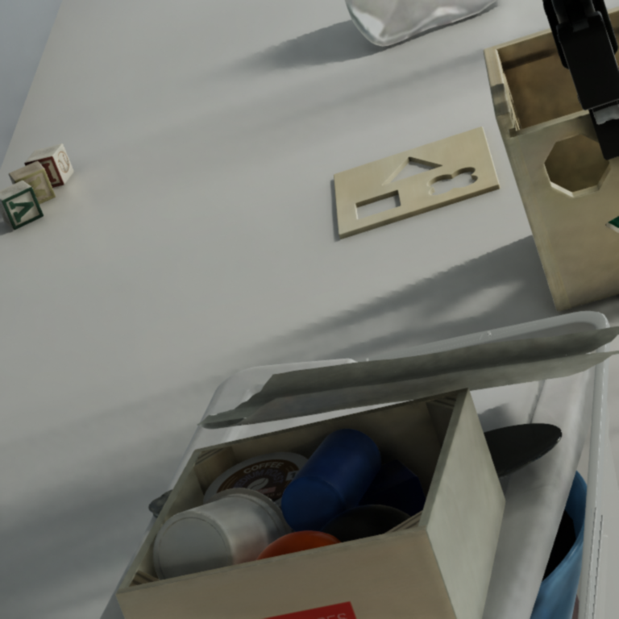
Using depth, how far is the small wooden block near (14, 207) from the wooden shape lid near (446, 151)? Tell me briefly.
About 0.41 meters, straight-line.

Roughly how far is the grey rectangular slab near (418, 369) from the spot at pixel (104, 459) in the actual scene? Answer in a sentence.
That's roughly 0.51 meters.

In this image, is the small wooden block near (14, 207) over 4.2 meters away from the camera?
No.

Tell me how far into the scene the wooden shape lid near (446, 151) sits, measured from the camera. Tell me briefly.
Somewhere near 1.67 meters.

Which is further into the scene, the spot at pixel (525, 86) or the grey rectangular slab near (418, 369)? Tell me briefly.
Farther: the spot at pixel (525, 86)

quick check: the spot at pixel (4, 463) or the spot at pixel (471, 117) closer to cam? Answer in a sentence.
It's the spot at pixel (4, 463).

